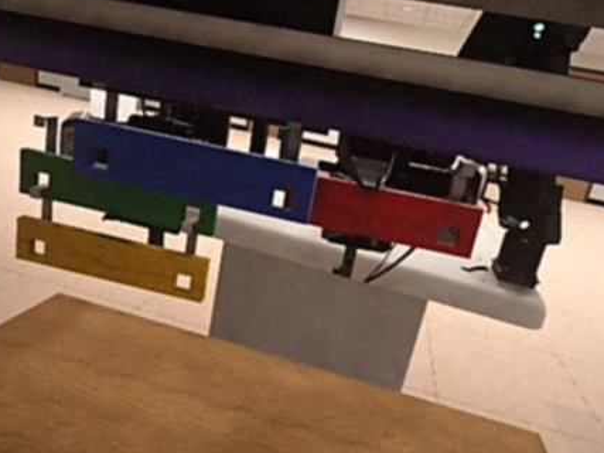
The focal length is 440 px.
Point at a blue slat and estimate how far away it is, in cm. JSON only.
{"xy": [202, 183], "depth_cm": 27.9}
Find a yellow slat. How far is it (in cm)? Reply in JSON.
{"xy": [123, 258], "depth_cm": 35.0}
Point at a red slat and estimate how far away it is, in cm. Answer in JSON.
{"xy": [405, 210], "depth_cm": 30.4}
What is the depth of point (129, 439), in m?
0.400
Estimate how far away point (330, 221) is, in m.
0.315
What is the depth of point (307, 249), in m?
0.689
